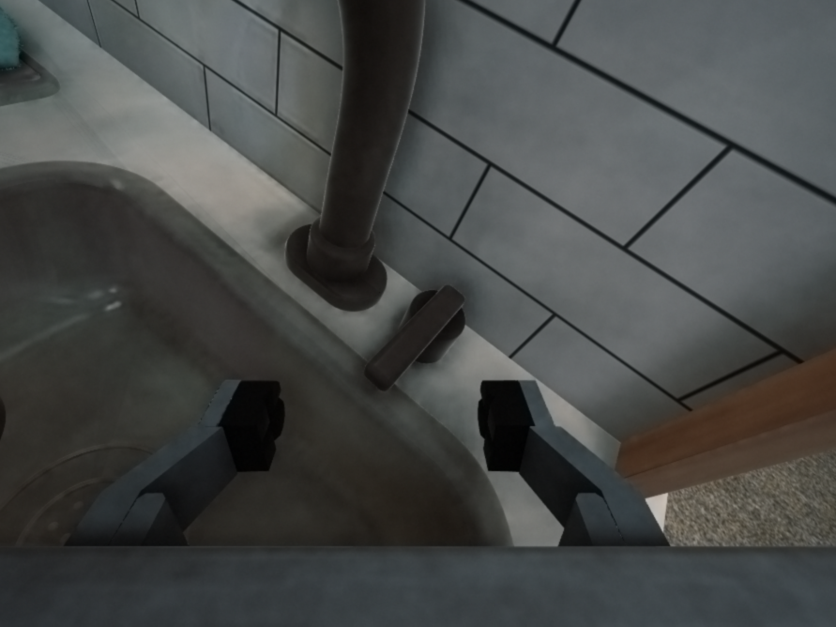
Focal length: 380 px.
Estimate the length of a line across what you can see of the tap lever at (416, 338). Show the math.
True size ≈ 2.0 cm
Opposite edges: (399, 325), (441, 357)
Size in pixels = √((441 − 399)² + (357 − 325)²) = 53 px
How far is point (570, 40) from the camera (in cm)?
9.6
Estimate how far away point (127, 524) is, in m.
0.072
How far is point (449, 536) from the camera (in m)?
0.121
